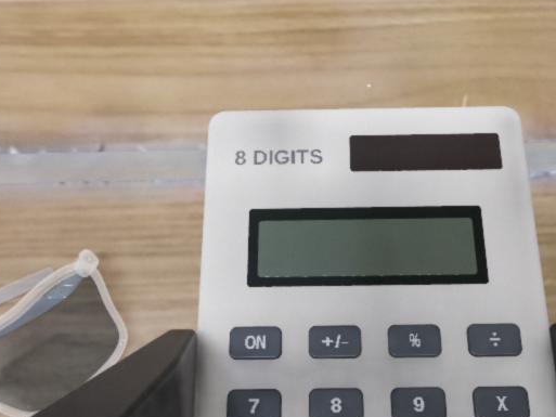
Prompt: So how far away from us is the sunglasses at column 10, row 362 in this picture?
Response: 26.1 centimetres

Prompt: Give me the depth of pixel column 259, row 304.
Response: 10.9 centimetres

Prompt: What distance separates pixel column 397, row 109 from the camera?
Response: 12.0 centimetres

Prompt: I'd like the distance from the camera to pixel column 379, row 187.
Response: 11.5 centimetres

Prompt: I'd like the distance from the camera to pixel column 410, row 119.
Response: 12.0 centimetres

